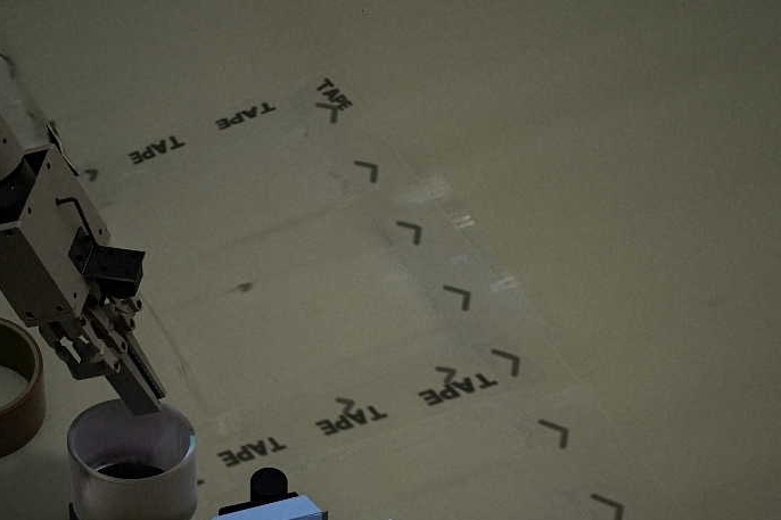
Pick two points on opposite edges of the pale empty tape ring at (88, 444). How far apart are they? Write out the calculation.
True size ≈ 8.4 cm
Edge pixels: (69, 471), (196, 468)
Size in pixels = √((196 − 69)² + (471 − 468)²) = 127 px
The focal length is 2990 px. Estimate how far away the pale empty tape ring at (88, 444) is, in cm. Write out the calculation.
Depth = focal length × true size / size in pixels = 2990 × 8.4 / 127 = 197.8 cm
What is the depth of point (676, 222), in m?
2.301
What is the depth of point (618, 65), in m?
2.414
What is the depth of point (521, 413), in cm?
217.2
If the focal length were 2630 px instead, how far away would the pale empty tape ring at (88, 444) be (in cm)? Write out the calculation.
Depth = focal length × true size / size in pixels = 2630 × 8.4 / 127 = 174.0 cm
